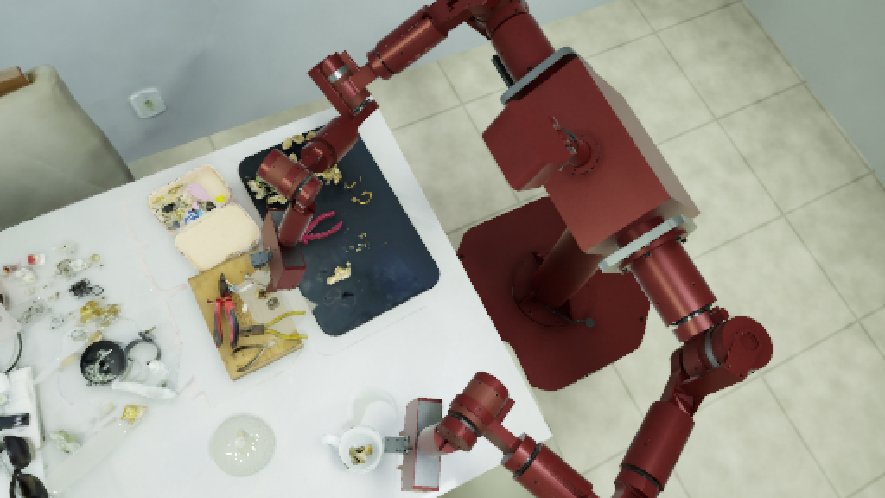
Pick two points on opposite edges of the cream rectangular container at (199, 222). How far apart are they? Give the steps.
Physical size ≈ 15.2 cm
Endpoints: (174, 239), (233, 200)
Size in pixels = sqrt((233 - 174)^2 + (239 - 200)^2) = 71 px
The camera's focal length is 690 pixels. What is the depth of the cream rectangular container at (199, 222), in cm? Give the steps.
Depth = focal length * physical size / size in pixels = 690 * 15.2 / 71 = 147.7 cm
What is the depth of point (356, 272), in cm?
150.4
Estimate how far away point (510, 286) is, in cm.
210.5
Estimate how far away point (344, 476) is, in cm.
137.8
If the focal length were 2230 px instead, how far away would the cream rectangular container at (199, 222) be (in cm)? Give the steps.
Depth = focal length * physical size / size in pixels = 2230 * 15.2 / 71 = 477.4 cm
